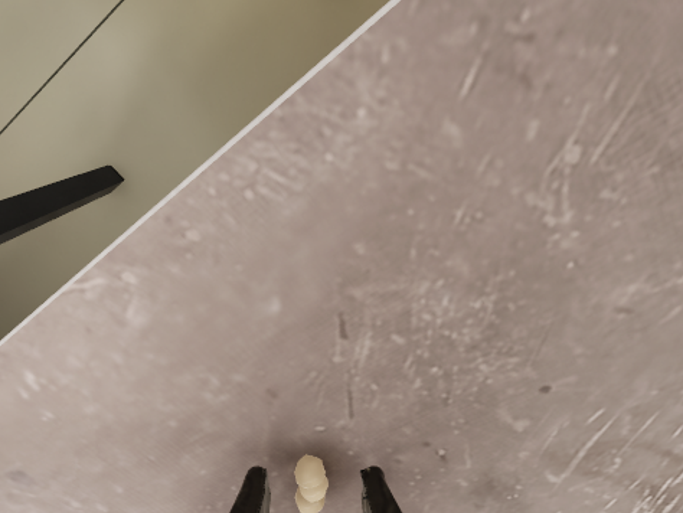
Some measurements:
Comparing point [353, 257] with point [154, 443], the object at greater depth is point [154, 443].
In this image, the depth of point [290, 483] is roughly 11.7 centimetres.
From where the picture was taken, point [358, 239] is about 8.5 centimetres away.
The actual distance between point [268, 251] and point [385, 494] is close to 6.9 centimetres.
